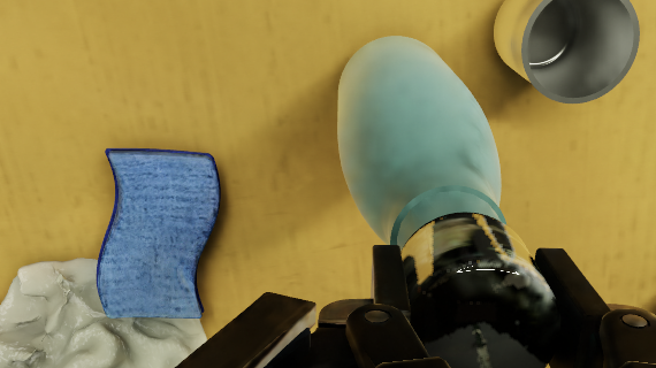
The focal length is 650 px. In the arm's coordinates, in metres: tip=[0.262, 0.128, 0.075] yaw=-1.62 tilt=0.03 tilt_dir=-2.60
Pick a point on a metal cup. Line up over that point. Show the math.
Metal cup: at (547, 24)
Spot straight below the gripper: (449, 240)
Gap right in the image ≈ 0.088 m
Gap up in the image ≈ 0.044 m
Image right, in the arm's axes = (cos(yaw), sin(yaw)) = (cos(-1.62), sin(-1.62)) = (-0.049, -0.999)
Image up, in the arm's axes = (-sin(yaw), cos(yaw)) = (0.999, -0.049)
Move = gap right × image right + gap up × image up = 0.088 × (-0.049, -0.999) + 0.044 × (0.999, -0.049) = (0.040, -0.090) m
Goal = tip + move = (0.262, 0.128) + (0.040, -0.090) = (0.302, 0.038) m
Length of the move = √(0.040² + (-0.090)²) = 0.098 m
Lined up already (within 0.02 m)? 0.098 ≥ 0.02, so no
